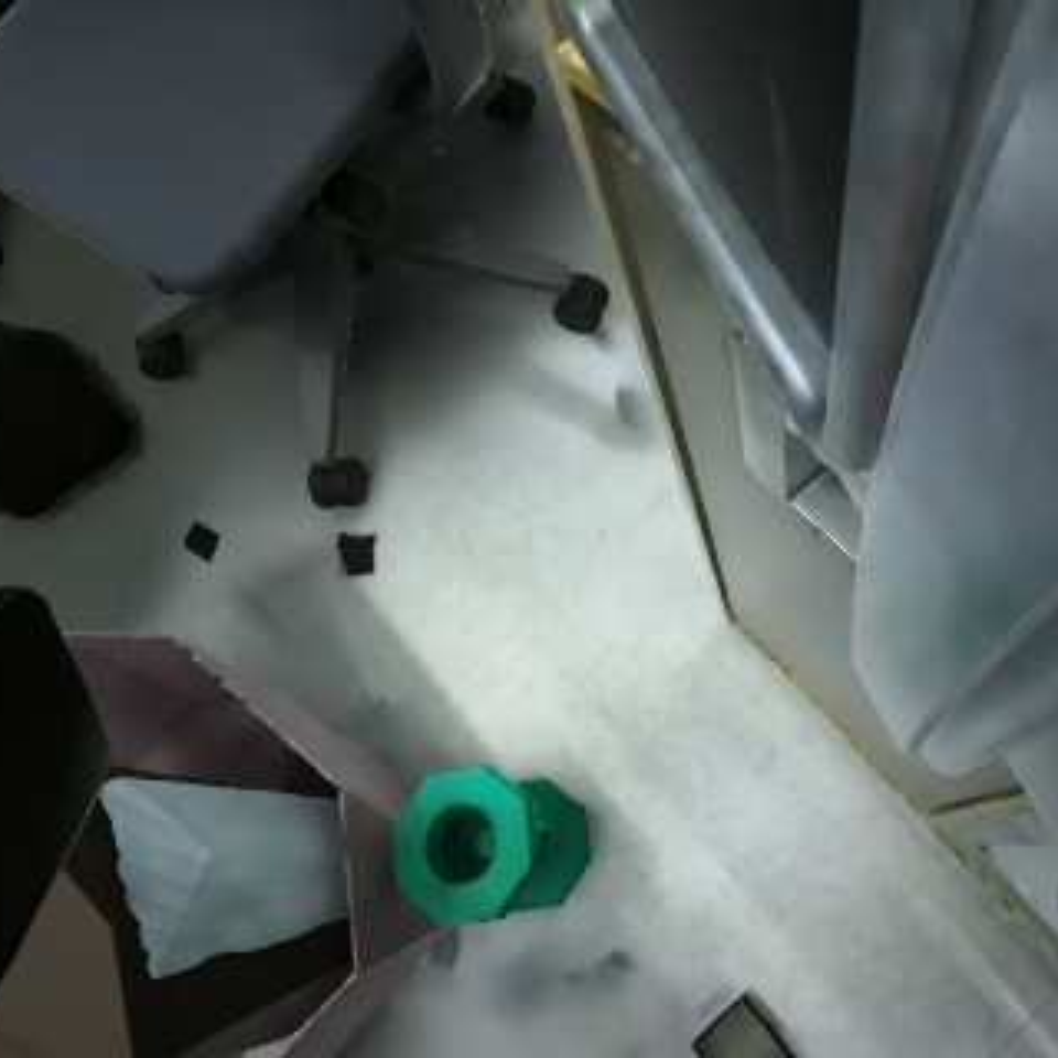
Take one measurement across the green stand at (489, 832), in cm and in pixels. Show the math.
Actual size: about 12.1 cm
Edges: (480, 767), (501, 918)
Size in the image = sqrt((501 - 480)^2 + (918 - 767)^2) = 152 px
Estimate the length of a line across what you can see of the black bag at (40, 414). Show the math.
Actual size: about 27.6 cm
Edges: (36, 327), (46, 512)
Size in the image = sqrt((46 - 36)^2 + (512 - 327)^2) = 185 px
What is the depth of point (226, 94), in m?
0.774
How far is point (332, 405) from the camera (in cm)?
103.4
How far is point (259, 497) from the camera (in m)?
1.142
